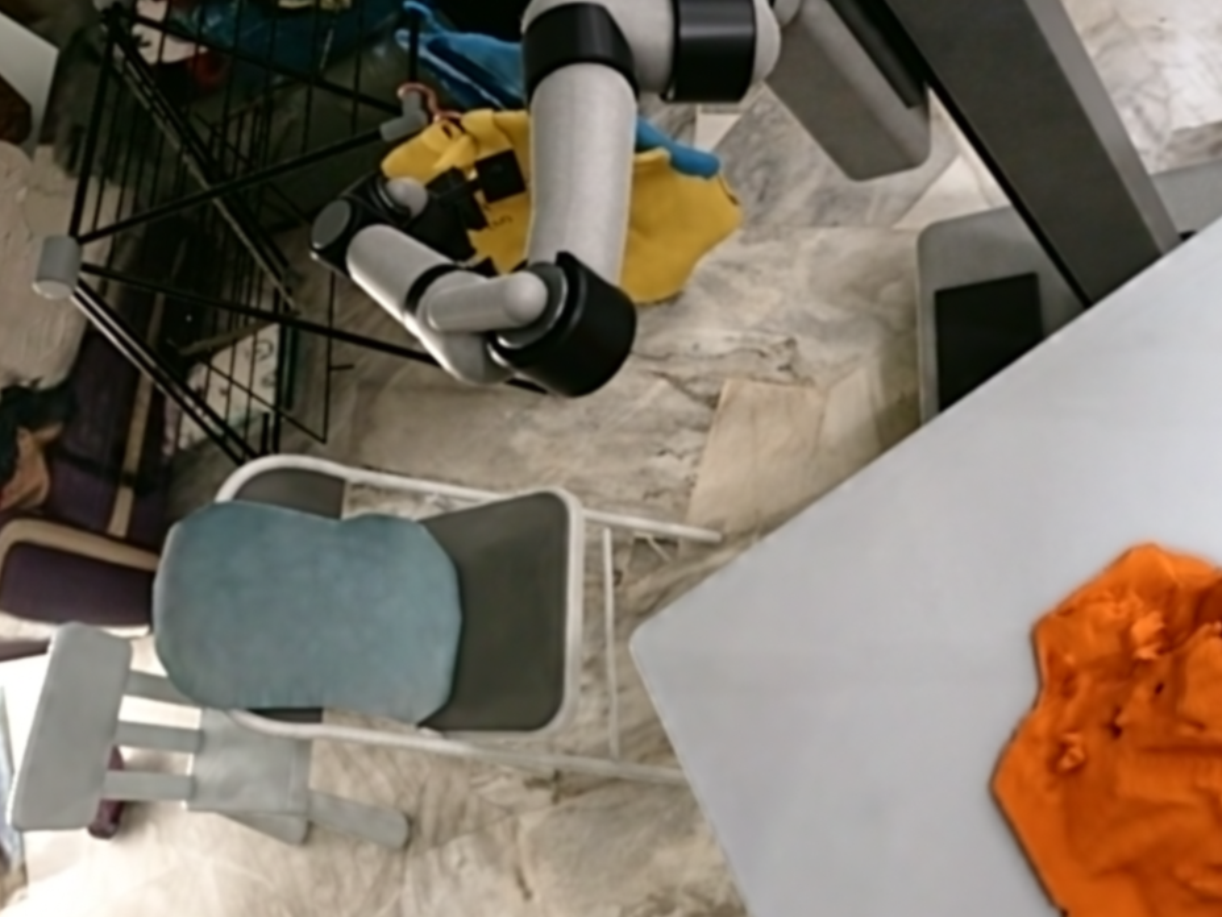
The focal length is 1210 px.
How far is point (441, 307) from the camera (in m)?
0.842
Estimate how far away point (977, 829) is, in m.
1.018
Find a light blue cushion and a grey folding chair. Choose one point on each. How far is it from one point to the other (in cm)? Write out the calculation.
Light blue cushion: at (302, 608), depth ≈ 171.5 cm
Grey folding chair: at (512, 700), depth ≈ 174.2 cm
Gap across the image ≈ 33.1 cm
Depth gap = 174.2 - 171.5 = 2.7 cm
Total distance = √(gap across the image² + depth gap²) = √(33.1² + 2.7²) = 33.2 cm
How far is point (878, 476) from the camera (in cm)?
119.5
